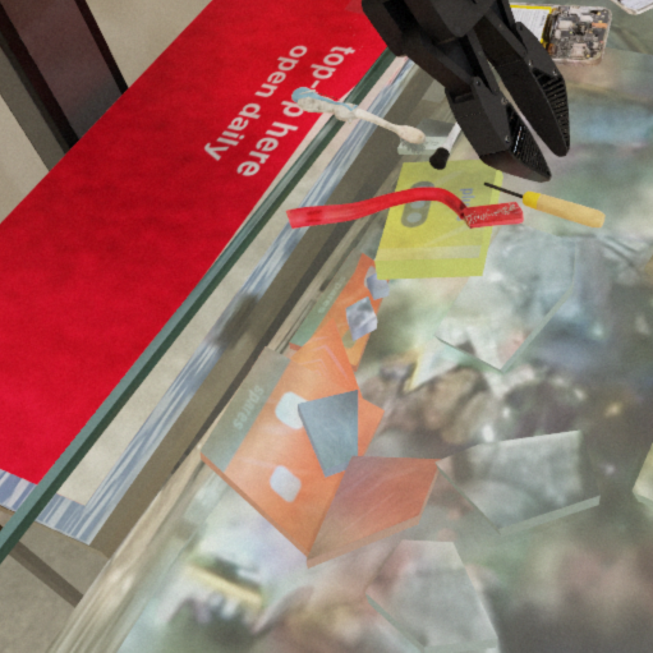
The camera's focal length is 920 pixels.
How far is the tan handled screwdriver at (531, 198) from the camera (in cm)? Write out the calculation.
Physical size ≈ 9.8 cm
Endpoints: (484, 184), (604, 221)
Size in the image = √((604 − 484)² + (221 − 184)²) = 126 px
Distance from the camera = focal length × physical size ÷ size in the image = 920 × 9.8 ÷ 126 = 71.6 cm
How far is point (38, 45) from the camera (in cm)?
125.5
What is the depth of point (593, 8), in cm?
81.6
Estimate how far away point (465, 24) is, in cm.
54.8
